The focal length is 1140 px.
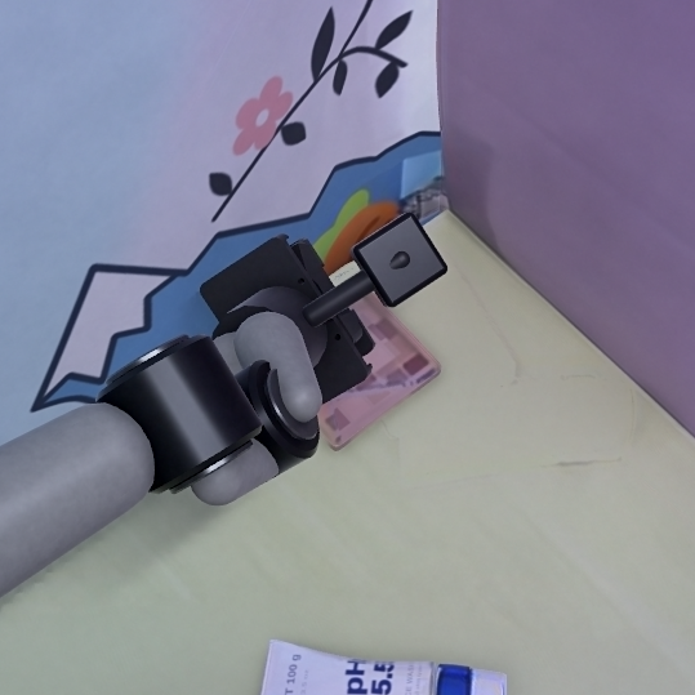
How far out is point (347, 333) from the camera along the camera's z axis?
68.7cm

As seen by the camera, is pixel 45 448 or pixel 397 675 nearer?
pixel 45 448

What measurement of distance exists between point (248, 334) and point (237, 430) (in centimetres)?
10.2

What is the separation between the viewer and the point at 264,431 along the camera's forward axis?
571 mm

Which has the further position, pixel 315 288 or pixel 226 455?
pixel 315 288

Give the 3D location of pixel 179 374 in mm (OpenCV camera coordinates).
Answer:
(-77, 12, 526)

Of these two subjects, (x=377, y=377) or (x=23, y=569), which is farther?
(x=377, y=377)

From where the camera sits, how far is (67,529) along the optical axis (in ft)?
1.64

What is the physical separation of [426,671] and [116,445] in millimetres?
299

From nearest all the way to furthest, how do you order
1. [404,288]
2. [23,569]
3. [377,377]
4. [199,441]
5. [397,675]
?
1. [23,569]
2. [199,441]
3. [404,288]
4. [397,675]
5. [377,377]

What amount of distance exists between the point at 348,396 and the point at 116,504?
1.130 ft

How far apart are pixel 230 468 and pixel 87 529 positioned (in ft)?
0.24

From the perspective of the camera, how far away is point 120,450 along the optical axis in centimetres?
51.1

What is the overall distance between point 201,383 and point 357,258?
0.15m

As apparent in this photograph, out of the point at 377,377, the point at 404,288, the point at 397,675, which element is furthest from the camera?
the point at 377,377

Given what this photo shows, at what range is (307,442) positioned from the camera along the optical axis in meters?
0.59

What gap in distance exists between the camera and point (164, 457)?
1.723 ft

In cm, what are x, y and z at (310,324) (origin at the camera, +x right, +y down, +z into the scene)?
(-2.2, -1.3, 65.9)

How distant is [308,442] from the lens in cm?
59.4

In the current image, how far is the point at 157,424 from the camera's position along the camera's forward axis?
1.717 ft

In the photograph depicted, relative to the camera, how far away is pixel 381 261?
2.119 feet

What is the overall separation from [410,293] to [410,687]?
249 mm

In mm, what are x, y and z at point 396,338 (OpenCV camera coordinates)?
(37, -7, 866)
